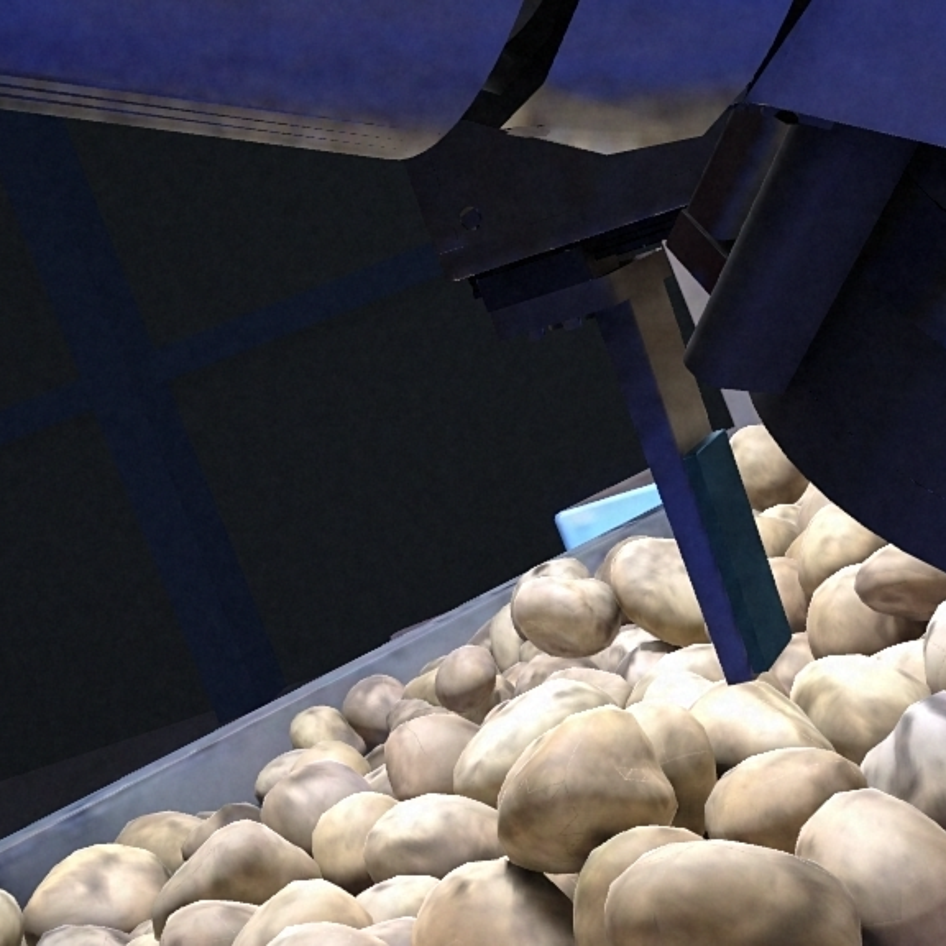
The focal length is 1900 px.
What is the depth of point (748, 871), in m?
0.42
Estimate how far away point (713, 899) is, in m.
0.42
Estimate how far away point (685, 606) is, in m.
0.80
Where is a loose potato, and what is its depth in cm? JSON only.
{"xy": [542, 828], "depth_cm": 49.2}
